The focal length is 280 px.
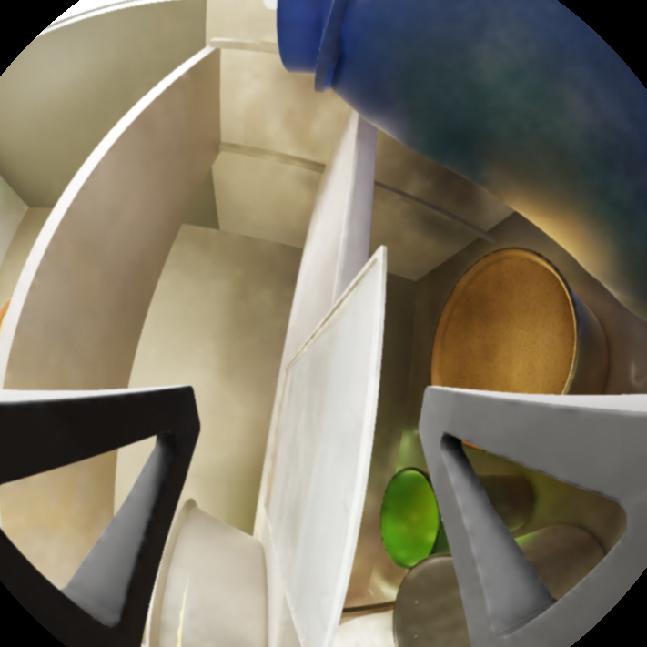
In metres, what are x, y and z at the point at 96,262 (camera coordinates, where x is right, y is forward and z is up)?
(-0.407, 0.380, 0.112)

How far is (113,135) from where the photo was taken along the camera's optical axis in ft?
1.007

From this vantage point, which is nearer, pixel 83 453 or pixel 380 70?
pixel 83 453

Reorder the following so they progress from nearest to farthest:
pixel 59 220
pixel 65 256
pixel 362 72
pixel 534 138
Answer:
pixel 534 138
pixel 362 72
pixel 59 220
pixel 65 256

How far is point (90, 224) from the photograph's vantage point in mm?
329

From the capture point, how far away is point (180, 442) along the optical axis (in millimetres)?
58

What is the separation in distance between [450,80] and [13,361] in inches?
21.33

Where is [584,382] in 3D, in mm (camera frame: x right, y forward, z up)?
(600, 433, -131)

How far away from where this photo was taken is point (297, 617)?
146mm

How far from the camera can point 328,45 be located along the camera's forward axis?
0.143 meters

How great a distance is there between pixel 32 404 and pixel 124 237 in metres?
0.601

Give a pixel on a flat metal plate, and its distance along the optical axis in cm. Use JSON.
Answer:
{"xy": [315, 486], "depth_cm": 20.4}

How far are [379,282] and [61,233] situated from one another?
0.436 metres

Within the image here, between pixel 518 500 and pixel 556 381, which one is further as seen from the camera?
pixel 518 500

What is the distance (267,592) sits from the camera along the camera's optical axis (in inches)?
11.11

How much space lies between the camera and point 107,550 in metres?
0.031

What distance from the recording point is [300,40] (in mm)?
153

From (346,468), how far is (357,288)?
0.438 ft
